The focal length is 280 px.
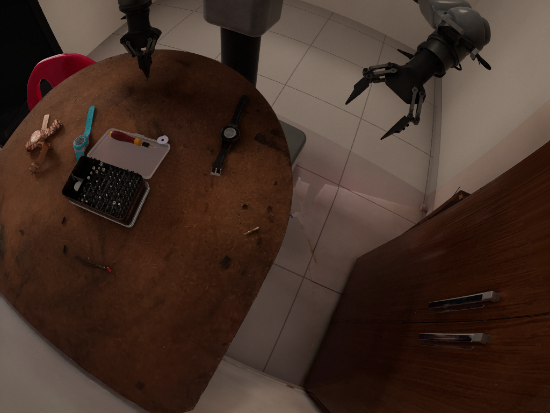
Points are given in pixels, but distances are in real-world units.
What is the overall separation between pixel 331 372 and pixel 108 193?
105.3 centimetres

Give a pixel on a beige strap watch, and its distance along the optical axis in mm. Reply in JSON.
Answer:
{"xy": [43, 151], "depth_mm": 485}

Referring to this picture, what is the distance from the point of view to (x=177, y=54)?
657 millimetres

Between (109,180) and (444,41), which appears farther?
(109,180)

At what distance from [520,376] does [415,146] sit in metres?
1.911

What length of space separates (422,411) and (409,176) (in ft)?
5.354

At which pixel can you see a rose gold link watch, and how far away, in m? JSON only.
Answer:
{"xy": [57, 122], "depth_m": 0.521}

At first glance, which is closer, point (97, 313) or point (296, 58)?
point (97, 313)

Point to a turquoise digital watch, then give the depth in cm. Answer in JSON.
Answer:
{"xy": [77, 144], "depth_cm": 50.2}

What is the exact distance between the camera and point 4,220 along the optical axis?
438 millimetres

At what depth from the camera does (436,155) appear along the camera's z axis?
1.837 meters

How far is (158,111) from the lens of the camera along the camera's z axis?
1.909ft

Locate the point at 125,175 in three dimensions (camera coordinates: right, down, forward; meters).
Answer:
(-0.280, -0.058, 0.475)

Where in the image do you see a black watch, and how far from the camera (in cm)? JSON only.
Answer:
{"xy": [232, 136], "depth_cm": 55.5}

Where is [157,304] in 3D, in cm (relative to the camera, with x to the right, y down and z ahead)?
(-20.4, 17.0, 44.0)

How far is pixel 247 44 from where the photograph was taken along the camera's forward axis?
752mm

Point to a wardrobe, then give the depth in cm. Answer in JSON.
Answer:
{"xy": [451, 251], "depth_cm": 65.4}

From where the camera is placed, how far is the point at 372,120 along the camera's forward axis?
193.0 cm

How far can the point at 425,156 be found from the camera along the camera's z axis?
6.183 ft

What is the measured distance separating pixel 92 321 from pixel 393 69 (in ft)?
2.298

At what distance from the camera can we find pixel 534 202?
39.9 centimetres
